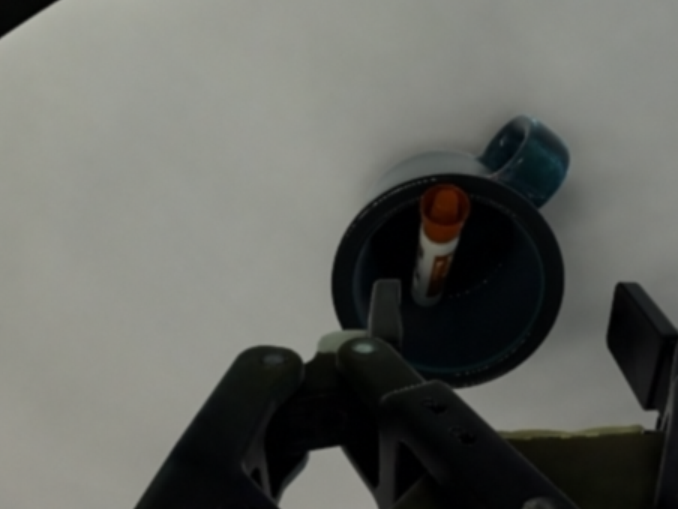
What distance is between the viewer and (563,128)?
0.996 ft

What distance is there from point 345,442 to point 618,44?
0.900 ft

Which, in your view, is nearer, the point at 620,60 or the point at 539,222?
the point at 539,222

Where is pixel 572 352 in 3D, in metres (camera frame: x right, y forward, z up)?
(0.150, 0.351, -0.066)

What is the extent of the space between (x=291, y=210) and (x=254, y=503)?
0.887ft

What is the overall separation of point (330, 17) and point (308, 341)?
0.655 ft

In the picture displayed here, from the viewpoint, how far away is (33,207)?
36.6 cm

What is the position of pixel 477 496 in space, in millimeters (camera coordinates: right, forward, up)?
(19, 75, -34)

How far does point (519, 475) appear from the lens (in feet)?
0.254

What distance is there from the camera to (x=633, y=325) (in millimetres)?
141

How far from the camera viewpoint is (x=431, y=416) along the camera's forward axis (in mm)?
92

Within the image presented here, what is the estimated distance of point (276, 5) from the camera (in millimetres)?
301

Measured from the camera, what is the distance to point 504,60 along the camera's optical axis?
29.5 centimetres

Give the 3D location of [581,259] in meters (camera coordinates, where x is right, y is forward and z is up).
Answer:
(0.146, 0.329, -0.004)

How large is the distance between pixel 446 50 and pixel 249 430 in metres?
0.258

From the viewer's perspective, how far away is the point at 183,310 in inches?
14.78

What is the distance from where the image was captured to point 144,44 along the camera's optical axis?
31.8 centimetres

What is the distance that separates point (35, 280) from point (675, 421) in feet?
1.352

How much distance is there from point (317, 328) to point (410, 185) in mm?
159

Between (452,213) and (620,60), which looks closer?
(452,213)
